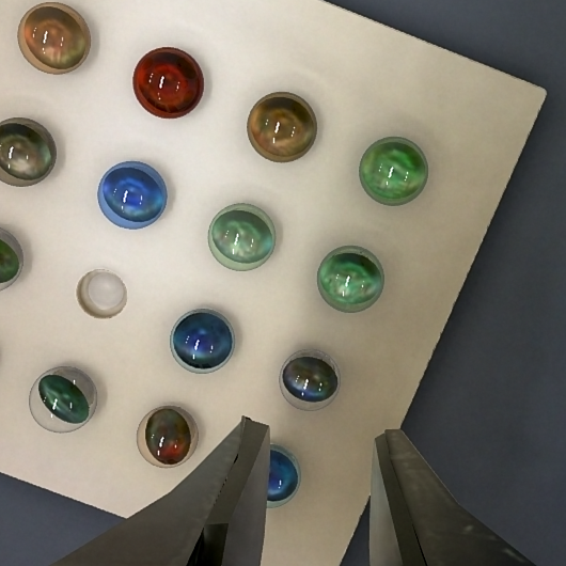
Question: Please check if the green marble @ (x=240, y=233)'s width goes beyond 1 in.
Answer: No

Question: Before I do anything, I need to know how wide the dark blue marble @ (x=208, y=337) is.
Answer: Approximately 0.5 in

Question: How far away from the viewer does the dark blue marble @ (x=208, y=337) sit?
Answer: Approximately 6.9 in

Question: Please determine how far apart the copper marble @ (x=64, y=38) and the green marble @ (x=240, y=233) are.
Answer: Approximately 2.0 in

